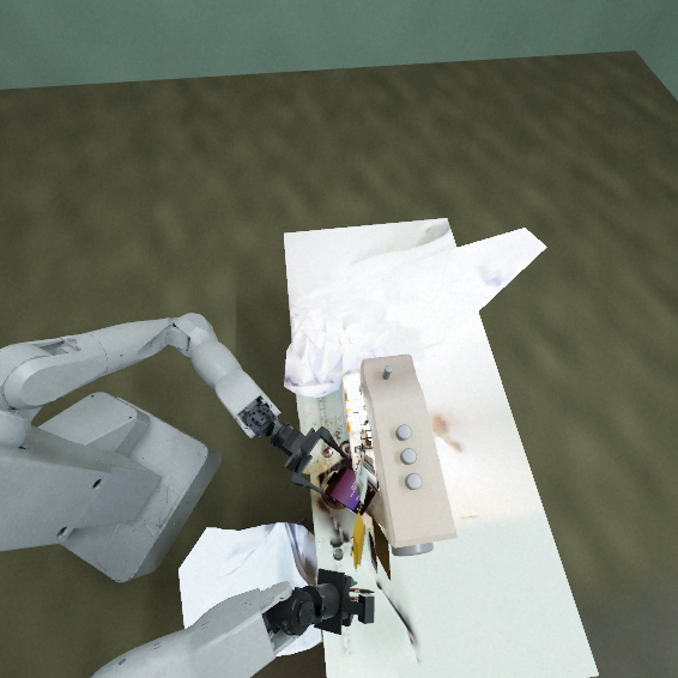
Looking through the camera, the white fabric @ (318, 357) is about 104.5 cm away.
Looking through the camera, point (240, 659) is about 61.5 cm away.
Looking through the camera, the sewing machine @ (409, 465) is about 63.7 cm away.
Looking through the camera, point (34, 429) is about 99.4 cm away.
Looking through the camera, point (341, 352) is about 104.3 cm away.
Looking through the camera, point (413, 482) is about 60.1 cm away.
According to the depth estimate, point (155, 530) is 132.7 cm from the camera.
